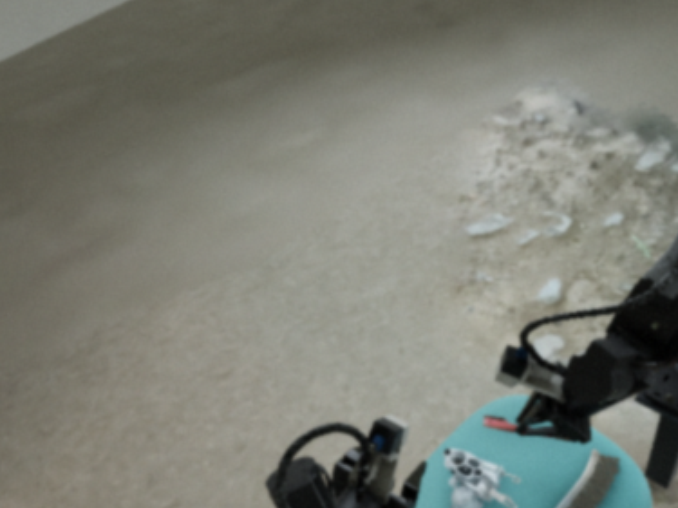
Prompt: How far apart are the silver carburetor at (467, 472) and pixel (480, 452) in real space, point to point?
Response: Approximately 7.0 centimetres

Prompt: How far apart are pixel (386, 505) and pixel (357, 507) in real space, point to point?
Response: Approximately 4.2 centimetres

Prompt: How far apart are pixel (566, 445) and pixel (610, 456) in real space, point to point?
Response: Approximately 6.0 centimetres

Prompt: How far apart are pixel (649, 505) and pixel (512, 434) in real space, point to point?
Response: Approximately 19.9 centimetres

Prompt: How much depth separates pixel (386, 505) from pixel (512, 434)?
Response: Approximately 22.1 centimetres

